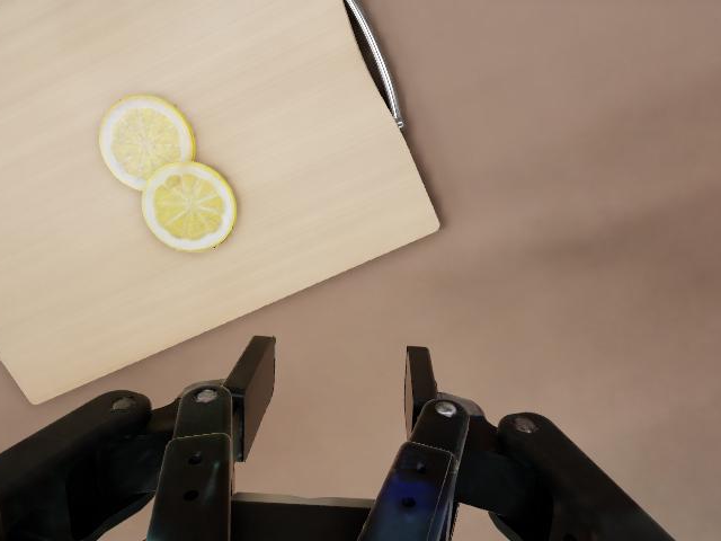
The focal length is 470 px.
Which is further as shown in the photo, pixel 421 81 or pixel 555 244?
pixel 555 244

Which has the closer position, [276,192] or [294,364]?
[276,192]

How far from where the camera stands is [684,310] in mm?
335

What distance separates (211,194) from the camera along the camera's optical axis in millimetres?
313

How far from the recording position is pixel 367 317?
348 millimetres

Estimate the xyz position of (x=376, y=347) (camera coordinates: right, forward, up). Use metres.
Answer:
(0.013, 0.354, -0.058)

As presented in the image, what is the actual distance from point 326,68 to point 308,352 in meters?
0.198

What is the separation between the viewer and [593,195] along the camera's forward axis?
318 mm

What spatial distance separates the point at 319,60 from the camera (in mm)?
294

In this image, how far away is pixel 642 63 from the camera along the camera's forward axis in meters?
0.296

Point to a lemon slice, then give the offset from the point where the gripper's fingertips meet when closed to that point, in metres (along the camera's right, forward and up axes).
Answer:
[158,133], offset (-0.123, 0.142, 0.121)

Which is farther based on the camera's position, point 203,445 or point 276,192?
point 276,192

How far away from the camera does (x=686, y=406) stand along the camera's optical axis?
353 mm

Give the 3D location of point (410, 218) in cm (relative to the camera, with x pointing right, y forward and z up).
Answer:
(3.4, 31.6, 3.5)

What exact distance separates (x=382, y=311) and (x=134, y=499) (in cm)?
24.3

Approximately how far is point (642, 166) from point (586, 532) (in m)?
0.296

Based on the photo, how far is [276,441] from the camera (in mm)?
378

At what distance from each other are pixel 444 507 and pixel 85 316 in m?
0.337
